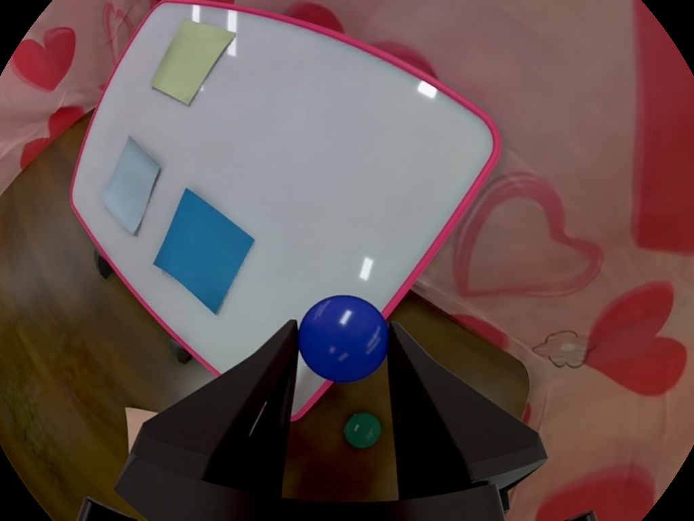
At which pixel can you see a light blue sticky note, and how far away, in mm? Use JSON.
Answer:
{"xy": [131, 190], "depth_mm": 197}

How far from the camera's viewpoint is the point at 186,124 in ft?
0.596

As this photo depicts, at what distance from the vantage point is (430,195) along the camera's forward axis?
0.162 metres

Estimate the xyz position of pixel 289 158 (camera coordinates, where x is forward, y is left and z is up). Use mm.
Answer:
(173, 39, 69)

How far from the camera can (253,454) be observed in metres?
0.053

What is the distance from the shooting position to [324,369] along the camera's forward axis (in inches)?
4.25

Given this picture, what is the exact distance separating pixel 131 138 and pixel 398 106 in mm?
253

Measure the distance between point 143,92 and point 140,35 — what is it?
0.104m

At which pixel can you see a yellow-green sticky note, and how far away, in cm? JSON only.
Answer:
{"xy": [185, 81], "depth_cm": 17.3}

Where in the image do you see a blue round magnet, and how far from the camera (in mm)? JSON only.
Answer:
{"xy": [351, 325], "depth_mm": 106}

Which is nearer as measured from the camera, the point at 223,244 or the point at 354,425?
the point at 223,244

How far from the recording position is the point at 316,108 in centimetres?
16.4

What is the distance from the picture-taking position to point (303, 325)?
11.1cm

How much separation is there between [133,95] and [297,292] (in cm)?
27.8

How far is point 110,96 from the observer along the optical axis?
0.634 feet

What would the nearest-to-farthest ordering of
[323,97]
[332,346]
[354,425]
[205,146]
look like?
[332,346] < [323,97] < [205,146] < [354,425]

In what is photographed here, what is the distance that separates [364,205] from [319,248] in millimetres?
41

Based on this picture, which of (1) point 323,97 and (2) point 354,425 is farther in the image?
(2) point 354,425

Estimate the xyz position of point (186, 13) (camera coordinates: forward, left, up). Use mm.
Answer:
(162, 168, 258)

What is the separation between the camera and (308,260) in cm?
18.3

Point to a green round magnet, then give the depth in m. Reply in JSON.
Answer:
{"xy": [364, 424], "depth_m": 0.241}
